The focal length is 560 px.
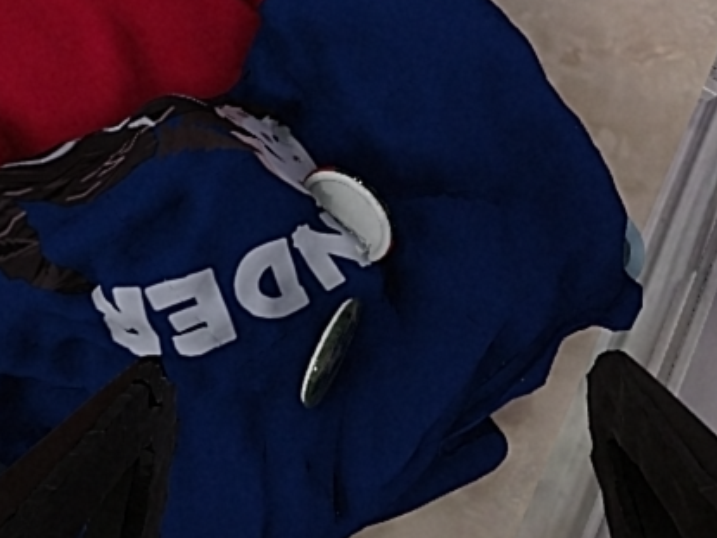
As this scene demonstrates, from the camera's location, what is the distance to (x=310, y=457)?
0.22 meters

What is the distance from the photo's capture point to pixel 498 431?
25.1 centimetres

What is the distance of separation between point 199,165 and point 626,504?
15.6 cm

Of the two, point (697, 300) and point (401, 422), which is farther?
point (697, 300)

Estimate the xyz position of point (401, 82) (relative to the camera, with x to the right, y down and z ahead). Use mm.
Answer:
(18, -79, 233)

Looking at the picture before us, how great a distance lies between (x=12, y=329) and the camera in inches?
8.16

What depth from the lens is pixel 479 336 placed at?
0.22 m

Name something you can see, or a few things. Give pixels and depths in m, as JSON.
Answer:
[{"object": "oval disc", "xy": [336, 185], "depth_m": 0.213}]

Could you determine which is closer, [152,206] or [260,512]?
[152,206]

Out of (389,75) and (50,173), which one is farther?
(389,75)

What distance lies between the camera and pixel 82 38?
20.8 centimetres

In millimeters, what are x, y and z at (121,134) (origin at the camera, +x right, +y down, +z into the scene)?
(-87, -50, 212)

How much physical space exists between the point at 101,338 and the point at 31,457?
13.4 centimetres

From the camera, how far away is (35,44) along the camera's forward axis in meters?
0.20

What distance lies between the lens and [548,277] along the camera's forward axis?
0.23 meters

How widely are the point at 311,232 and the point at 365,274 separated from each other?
2.8 cm

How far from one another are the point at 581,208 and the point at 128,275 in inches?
6.98

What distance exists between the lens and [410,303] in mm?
240
